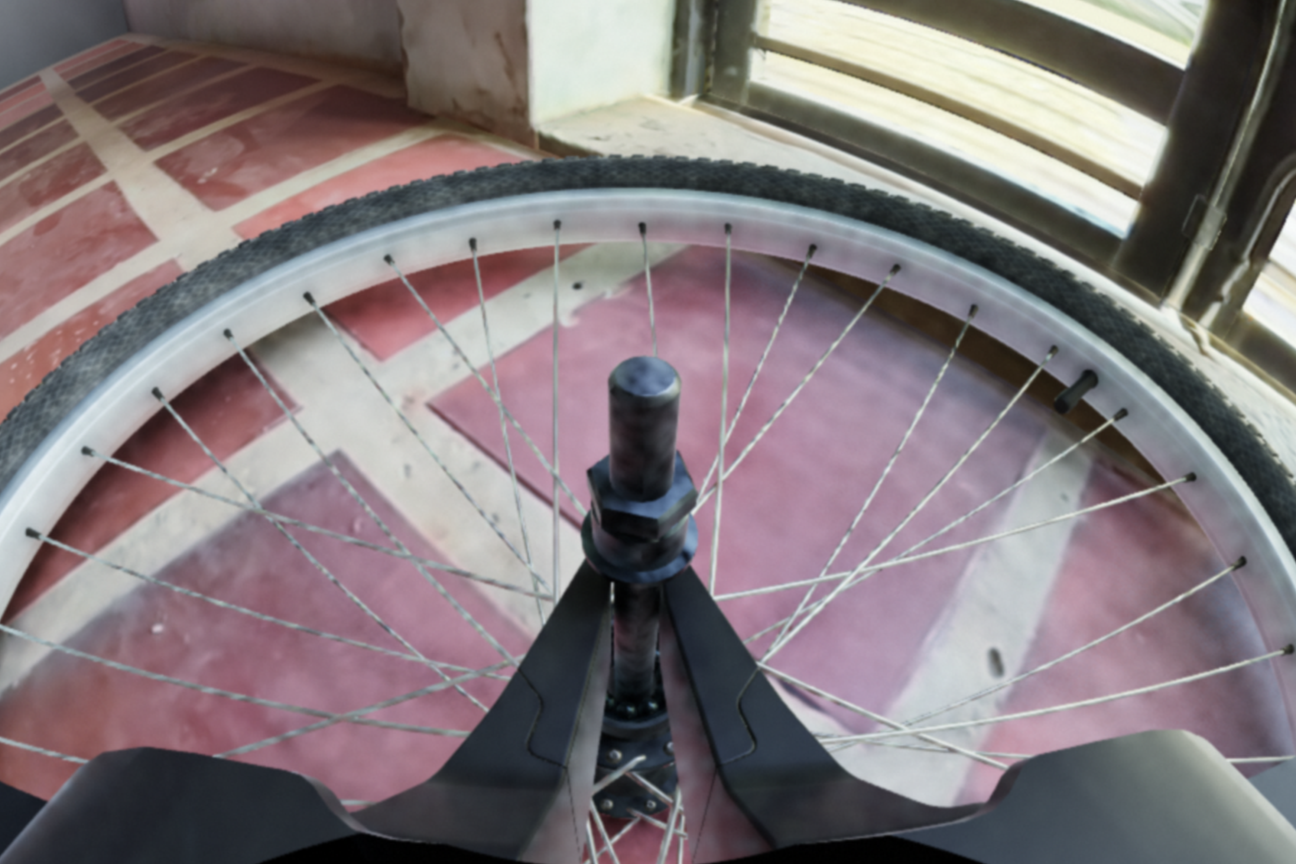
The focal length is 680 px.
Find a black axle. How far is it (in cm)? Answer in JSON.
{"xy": [646, 484], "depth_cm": 9.1}
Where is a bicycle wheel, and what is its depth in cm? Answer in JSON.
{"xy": [64, 429], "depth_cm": 23.4}
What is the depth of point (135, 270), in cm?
41.2
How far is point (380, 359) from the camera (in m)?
0.34
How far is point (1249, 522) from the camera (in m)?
0.20
